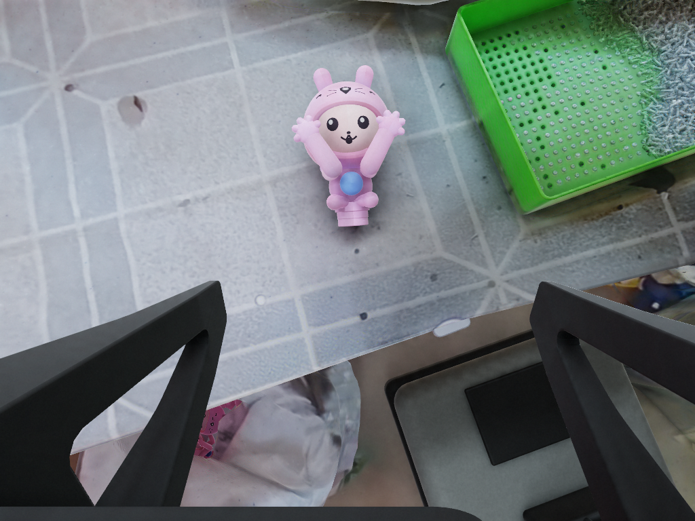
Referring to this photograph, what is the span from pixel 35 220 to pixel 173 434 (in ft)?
0.92

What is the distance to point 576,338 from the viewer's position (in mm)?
101

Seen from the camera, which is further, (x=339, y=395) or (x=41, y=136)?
(x=339, y=395)

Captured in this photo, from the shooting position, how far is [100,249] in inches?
11.10

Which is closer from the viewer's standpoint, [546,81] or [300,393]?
[546,81]

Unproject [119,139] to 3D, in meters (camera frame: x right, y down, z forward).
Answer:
(-0.171, -0.091, 0.296)

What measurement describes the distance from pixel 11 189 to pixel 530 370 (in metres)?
0.83

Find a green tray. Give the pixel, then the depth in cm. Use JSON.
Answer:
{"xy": [544, 151], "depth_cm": 28.5}

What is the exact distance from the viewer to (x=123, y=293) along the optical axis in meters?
0.28

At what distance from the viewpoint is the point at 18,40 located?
309mm

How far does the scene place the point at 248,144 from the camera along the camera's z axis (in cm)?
29.6

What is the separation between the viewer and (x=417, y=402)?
77.8 cm

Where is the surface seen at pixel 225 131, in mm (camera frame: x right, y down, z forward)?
(-92, -98, 298)

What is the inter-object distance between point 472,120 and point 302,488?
52.7cm

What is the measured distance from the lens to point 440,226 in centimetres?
28.4

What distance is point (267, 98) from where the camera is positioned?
0.993ft

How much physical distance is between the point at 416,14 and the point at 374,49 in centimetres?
4.5

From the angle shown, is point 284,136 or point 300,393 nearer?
point 284,136
